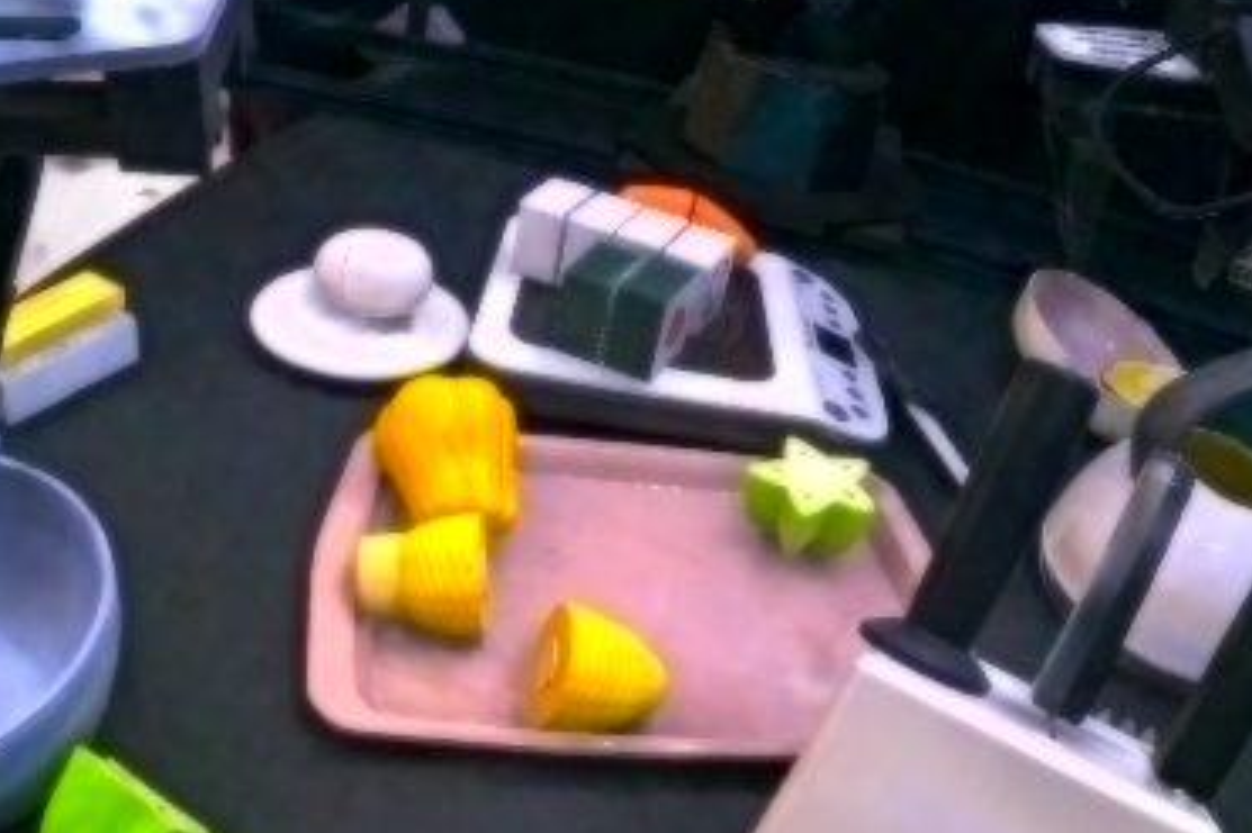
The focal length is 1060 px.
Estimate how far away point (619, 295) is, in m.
0.401
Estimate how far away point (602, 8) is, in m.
0.831
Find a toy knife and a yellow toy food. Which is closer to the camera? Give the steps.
Toy knife: pixel (1088, 652), depth ≈ 17.8 cm
Yellow toy food: pixel (572, 666), depth ≈ 28.3 cm
Depths: 17.8 < 28.3
Answer: toy knife
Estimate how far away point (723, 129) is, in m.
0.649
